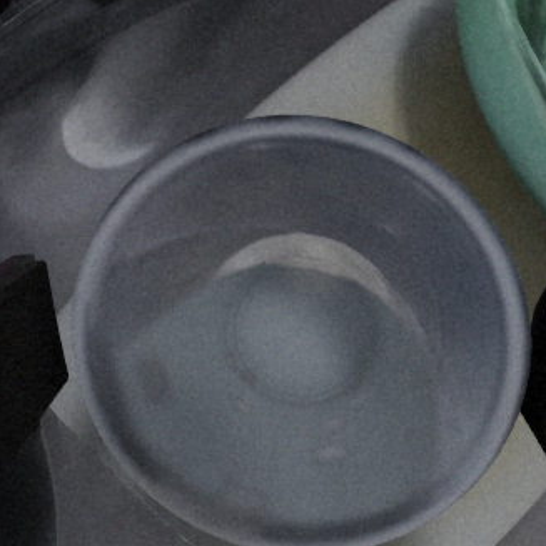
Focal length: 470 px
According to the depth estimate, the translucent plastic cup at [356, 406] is 5 inches from the camera.
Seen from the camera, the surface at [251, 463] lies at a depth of 4 inches.
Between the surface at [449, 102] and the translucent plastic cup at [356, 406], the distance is 5 inches.
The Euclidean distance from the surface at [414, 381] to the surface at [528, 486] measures 4 inches.
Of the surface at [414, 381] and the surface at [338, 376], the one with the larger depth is the surface at [338, 376].
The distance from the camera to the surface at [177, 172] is 3 inches.
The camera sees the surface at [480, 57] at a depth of 5 inches.
